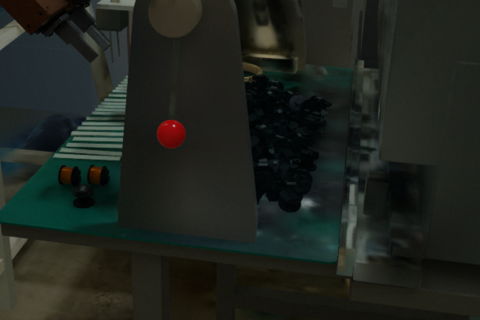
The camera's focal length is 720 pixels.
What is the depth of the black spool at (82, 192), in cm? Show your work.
True size ~ 3.2 cm
Edge pixels: (82, 184), (84, 207)
Size in the image = sqrt((84 - 82)**2 + (207 - 184)**2) = 23 px
Distance = focal length * true size / size in the image = 720 * 3.2 / 23 = 100.2 cm
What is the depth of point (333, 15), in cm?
252.2
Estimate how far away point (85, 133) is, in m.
1.16
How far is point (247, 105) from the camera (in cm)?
118.3
